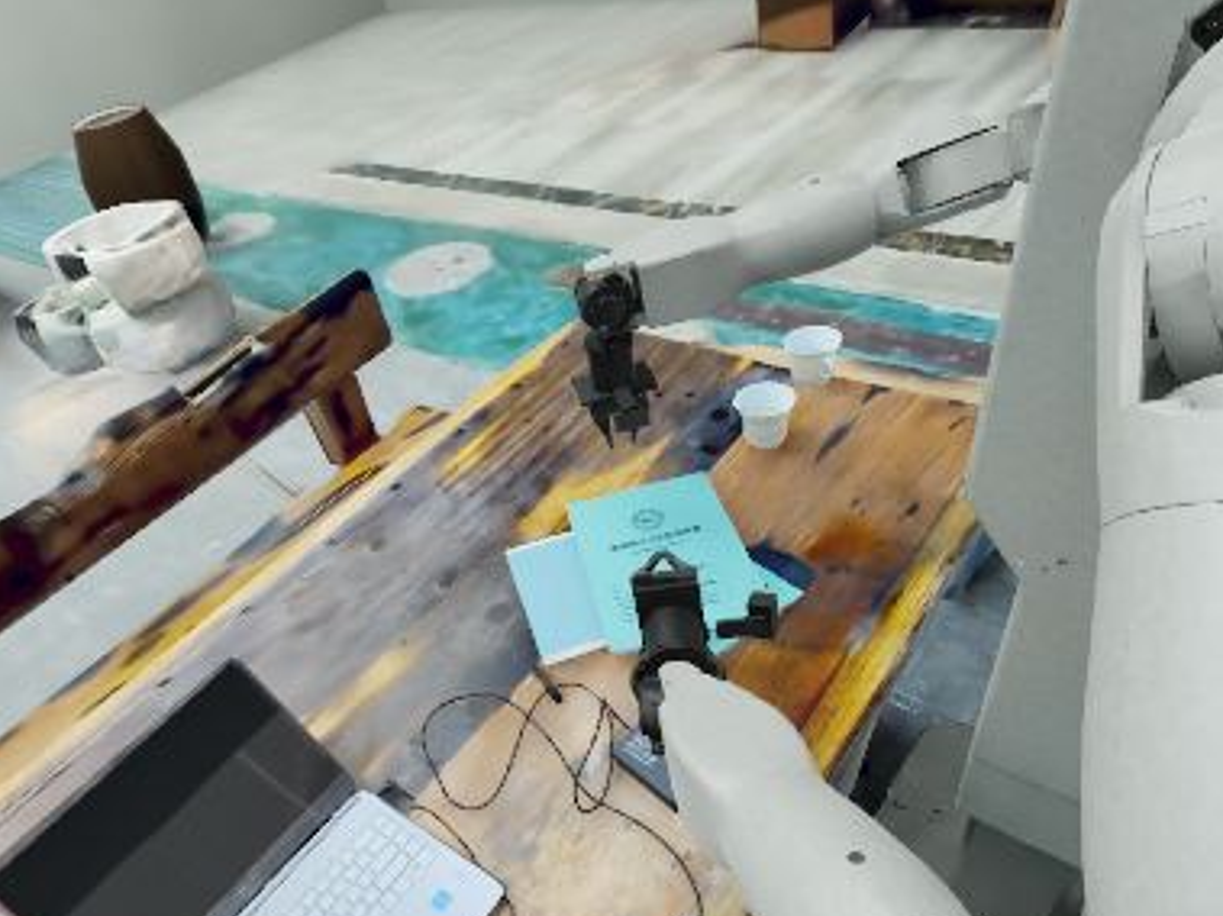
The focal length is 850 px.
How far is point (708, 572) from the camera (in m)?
1.106
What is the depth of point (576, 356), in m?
1.568
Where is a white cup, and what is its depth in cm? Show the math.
Pixel: (814, 362)
Endpoints: (813, 325), (813, 387)
Span in pixels = 387 - 325 = 62 px
True span ≈ 10.5 cm
Distance from the camera = focal length * true span / span in pixels = 850 * 10.5 / 62 = 144.0 cm
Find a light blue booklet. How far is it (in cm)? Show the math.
Pixel: (553, 598)
Endpoints: (526, 608), (590, 587)
Span in pixels = sqrt((590 - 526)^2 + (608 - 587)^2) = 67 px
True span ≈ 9.1 cm
Distance from the camera = focal length * true span / span in pixels = 850 * 9.1 / 67 = 115.4 cm
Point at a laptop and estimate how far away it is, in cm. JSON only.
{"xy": [204, 798], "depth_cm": 91.5}
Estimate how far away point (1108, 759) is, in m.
0.347
